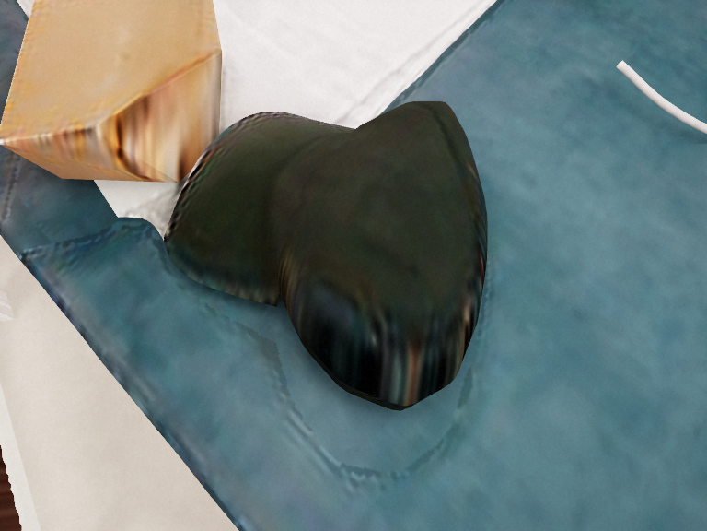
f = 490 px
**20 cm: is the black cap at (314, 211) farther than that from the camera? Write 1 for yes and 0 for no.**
1

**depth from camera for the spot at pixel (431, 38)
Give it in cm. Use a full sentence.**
In camera coordinates, the spot at pixel (431, 38) has a depth of 42.1 cm.

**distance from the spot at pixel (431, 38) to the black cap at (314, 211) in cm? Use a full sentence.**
The Euclidean distance from the spot at pixel (431, 38) to the black cap at (314, 211) measures 22.9 cm.

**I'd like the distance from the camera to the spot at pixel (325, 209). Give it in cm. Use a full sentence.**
The spot at pixel (325, 209) appears at a camera distance of 28.5 cm.

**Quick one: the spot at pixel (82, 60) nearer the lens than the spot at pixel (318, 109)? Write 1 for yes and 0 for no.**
1

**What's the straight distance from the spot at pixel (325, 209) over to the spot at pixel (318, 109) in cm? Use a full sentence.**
The distance of the spot at pixel (325, 209) from the spot at pixel (318, 109) is about 14.3 cm.

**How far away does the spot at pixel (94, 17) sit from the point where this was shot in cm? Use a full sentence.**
From where the picture was taken, the spot at pixel (94, 17) is about 35.2 cm away.

